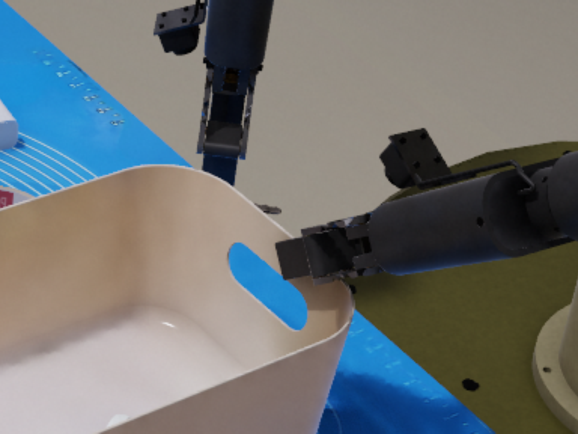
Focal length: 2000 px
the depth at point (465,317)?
Roughly 4.9 ft
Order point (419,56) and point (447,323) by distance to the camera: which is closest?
Point (447,323)
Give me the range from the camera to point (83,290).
Roughly 4.2 ft
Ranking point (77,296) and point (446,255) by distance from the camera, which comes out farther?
Point (77,296)
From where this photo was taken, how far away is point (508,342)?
Roughly 4.8 ft
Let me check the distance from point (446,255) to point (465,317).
Roughly 1.5 ft
